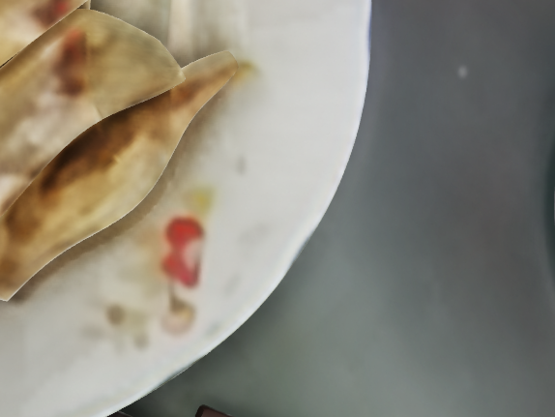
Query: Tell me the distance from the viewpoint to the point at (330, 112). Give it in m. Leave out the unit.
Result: 0.154
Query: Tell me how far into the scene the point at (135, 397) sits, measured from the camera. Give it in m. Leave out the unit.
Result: 0.130
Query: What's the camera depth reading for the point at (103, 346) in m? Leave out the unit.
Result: 0.134
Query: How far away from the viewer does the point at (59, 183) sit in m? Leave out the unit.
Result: 0.136
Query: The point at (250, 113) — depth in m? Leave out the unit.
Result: 0.156
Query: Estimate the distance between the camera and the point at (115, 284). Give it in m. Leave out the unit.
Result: 0.141
